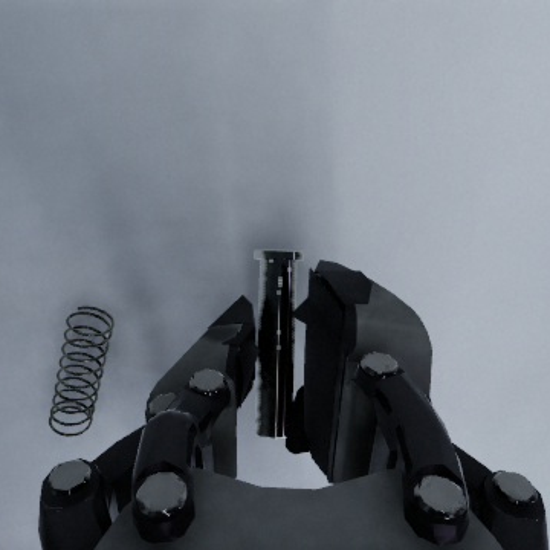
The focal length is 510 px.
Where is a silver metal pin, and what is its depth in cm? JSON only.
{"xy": [280, 265], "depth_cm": 15.6}
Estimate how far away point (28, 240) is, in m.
0.167
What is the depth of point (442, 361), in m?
0.235
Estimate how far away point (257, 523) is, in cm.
8.1
